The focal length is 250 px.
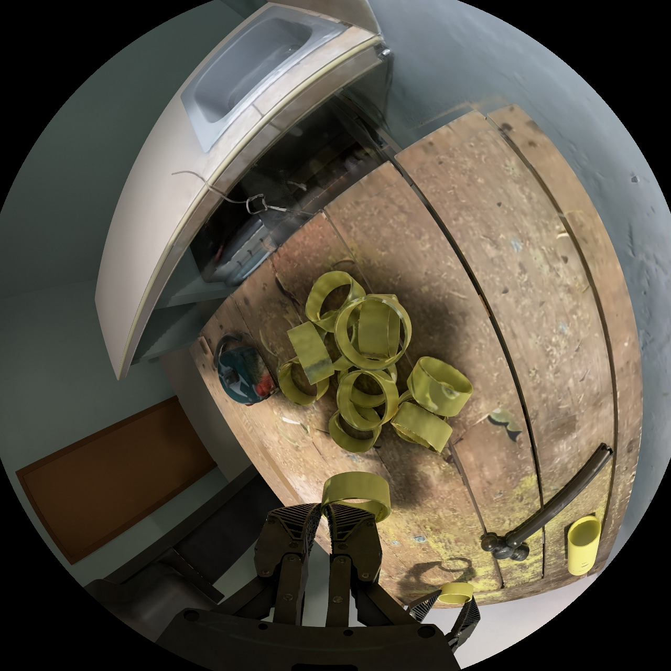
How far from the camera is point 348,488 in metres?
0.143

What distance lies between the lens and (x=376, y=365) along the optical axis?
0.173 metres

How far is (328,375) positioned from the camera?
204 mm

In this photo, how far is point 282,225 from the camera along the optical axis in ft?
3.057

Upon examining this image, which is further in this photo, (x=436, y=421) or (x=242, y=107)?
(x=242, y=107)

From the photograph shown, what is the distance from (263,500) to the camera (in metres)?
0.605

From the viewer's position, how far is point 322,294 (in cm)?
22.7

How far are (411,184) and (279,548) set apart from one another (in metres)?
0.781

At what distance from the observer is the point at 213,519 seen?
0.462 metres

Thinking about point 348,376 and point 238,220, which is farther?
point 238,220

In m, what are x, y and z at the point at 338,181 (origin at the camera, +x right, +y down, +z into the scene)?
(0.017, -0.763, 1.057)

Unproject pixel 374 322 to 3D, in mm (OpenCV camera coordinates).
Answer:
(27, -9, 169)

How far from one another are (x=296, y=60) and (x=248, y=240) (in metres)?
0.744

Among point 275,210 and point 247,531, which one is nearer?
point 247,531

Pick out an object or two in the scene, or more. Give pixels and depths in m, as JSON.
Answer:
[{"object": "teal tape measure", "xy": [246, 386], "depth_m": 0.272}, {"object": "ball peen hammer", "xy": [515, 546], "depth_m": 0.170}, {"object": "sink", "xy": [243, 79], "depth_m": 0.462}, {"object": "yellow ring", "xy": [369, 485], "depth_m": 0.145}]

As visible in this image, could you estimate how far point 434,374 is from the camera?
0.204 m

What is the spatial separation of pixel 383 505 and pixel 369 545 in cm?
7.6

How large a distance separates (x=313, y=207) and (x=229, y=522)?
1352 mm
